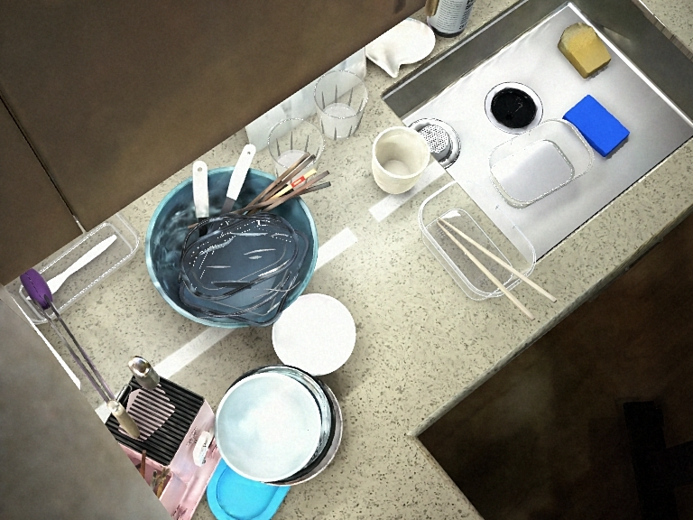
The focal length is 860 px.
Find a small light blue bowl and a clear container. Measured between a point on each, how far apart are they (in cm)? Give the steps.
Small light blue bowl: pixel (284, 435), depth: about 125.4 cm
Clear container: pixel (546, 154), depth: about 166.4 cm
Difference across the image: about 66.3 cm
Depth difference = 166.4 - 125.4 = 41.0 cm
Total distance = sqrt(difference across the image^2 + depth difference^2) = sqrt(66.3^2 + 41.0^2) = 78.0 cm
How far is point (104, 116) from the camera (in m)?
0.641
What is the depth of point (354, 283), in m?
1.391
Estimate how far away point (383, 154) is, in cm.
144.3
